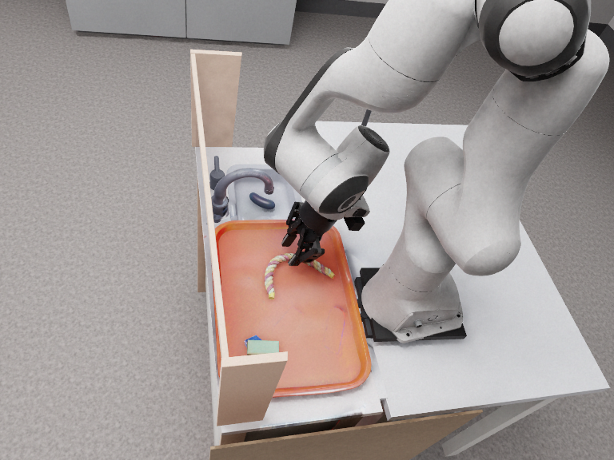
What's the spatial distance between the spot at pixel [184, 183] and the spot at pixel [601, 437] (cm)?
Estimated: 193 centimeters.
What distance separates the spot at pixel [601, 437] from the camera (cm)?
The depth is 175 centimeters.
The spot at pixel [566, 328] is how far from the camera (cm)?
111 centimeters.
Checking: how far is the spot at pixel [28, 320] from my camera right now (cm)?
About 164 centimeters from the camera.
